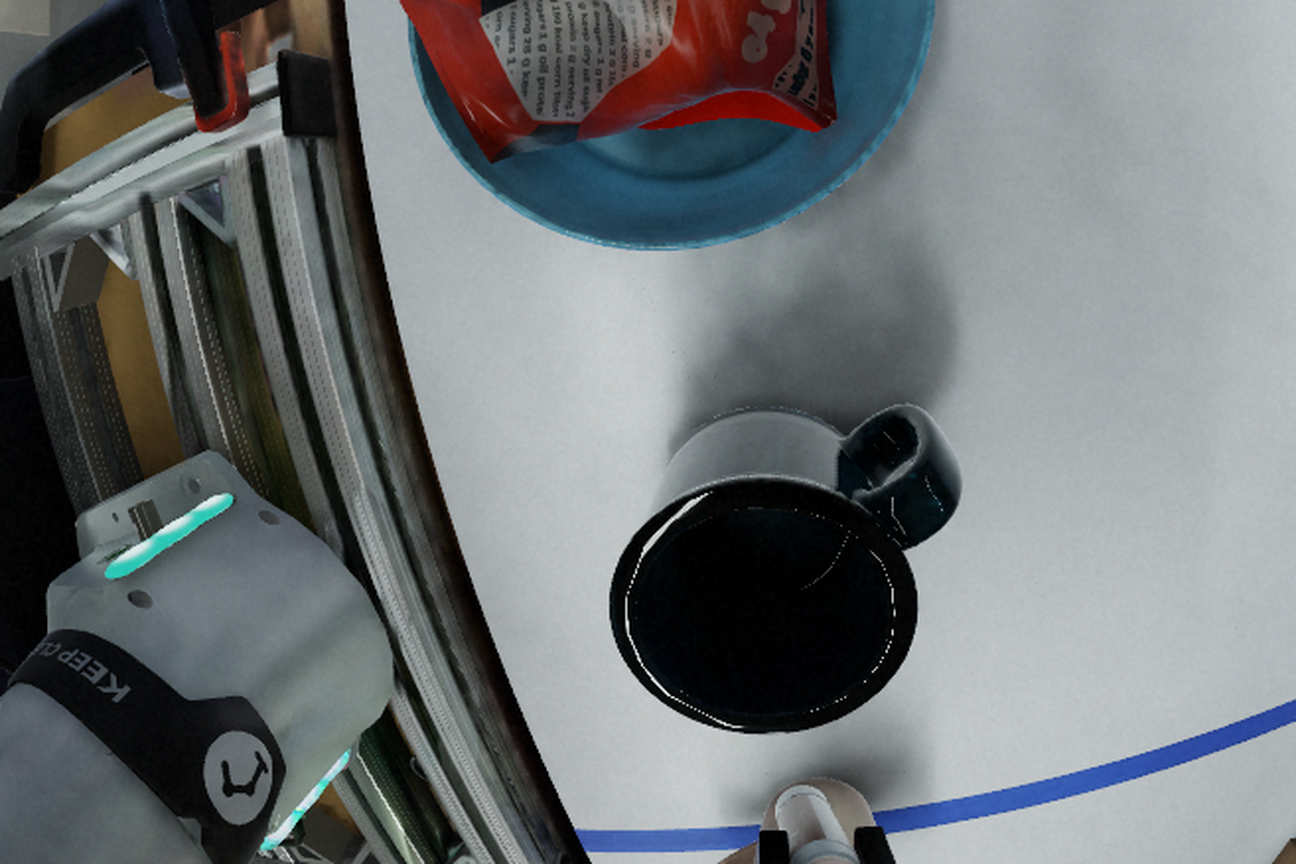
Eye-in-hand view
Quick one: is the dark cup near (x=792, y=642) under 44 mm wide? True or false?
Answer:
false
I'd like the distance from the camera to the dark cup near (x=792, y=642).
Answer:
about 281 mm
